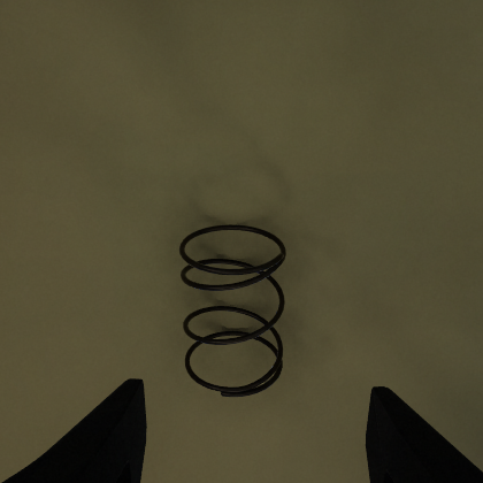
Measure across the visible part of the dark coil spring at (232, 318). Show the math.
Actual size ≈ 4.7 cm
Edge pixels: (232, 224), (232, 396)
Size in pixels = 396 - 224 = 172 px
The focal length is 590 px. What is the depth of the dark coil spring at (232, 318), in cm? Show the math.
Depth = focal length · actual size / size in pixels = 590 · 4.7 / 172 = 16.1 cm
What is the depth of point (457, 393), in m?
0.19
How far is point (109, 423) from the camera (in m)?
0.09
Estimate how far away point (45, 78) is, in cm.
15.4
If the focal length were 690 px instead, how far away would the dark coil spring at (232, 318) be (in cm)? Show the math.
Depth = focal length · actual size / size in pixels = 690 · 4.7 / 172 = 18.9 cm
